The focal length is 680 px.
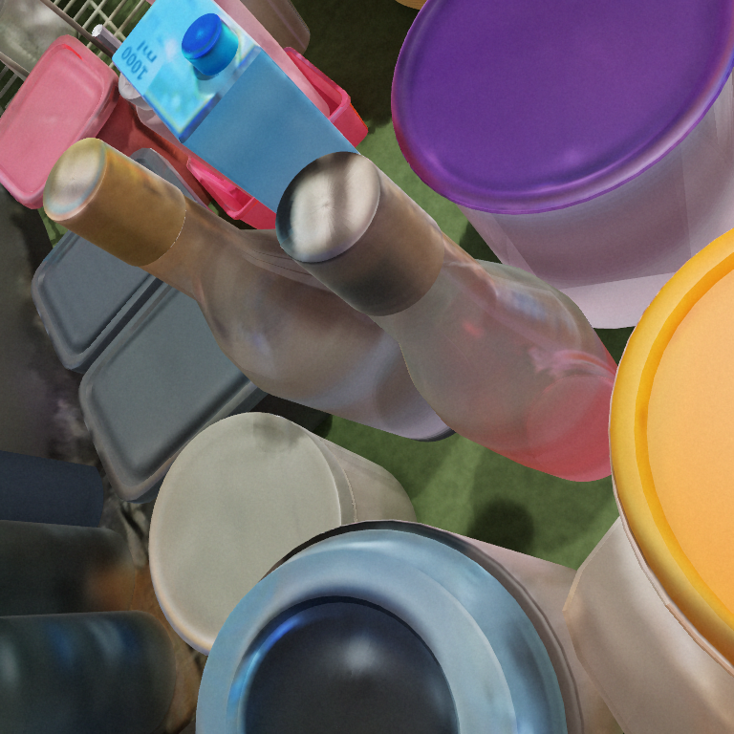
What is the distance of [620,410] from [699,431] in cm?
1.4

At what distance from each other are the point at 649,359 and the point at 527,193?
150mm

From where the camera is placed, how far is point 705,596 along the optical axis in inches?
4.48

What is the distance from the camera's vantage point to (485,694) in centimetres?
17.3

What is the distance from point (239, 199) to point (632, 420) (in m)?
0.496

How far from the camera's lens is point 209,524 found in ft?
1.192

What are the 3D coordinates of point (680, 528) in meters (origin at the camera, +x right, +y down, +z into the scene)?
(0.056, 0.029, 0.120)

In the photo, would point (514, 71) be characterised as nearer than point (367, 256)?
No

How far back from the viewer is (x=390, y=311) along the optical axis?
0.590 feet

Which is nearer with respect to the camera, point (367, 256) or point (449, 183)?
point (367, 256)

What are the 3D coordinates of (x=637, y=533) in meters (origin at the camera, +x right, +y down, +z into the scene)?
(0.049, 0.030, 0.121)

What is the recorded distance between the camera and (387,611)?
0.191 m

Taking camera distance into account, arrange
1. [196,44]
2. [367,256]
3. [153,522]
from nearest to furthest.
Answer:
1. [367,256]
2. [196,44]
3. [153,522]

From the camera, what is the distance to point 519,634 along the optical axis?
18.5cm

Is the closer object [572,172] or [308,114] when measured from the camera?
[572,172]

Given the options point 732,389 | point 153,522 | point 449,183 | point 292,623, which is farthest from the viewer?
point 153,522

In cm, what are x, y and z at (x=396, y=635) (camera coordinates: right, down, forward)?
(0.8, 7.5, 19.0)

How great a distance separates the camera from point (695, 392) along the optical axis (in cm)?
12.4

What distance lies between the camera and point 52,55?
1.760ft

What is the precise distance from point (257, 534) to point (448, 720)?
186 millimetres

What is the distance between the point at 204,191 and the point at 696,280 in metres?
0.516

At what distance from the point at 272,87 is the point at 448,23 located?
87mm

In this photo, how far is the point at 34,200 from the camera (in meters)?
0.488
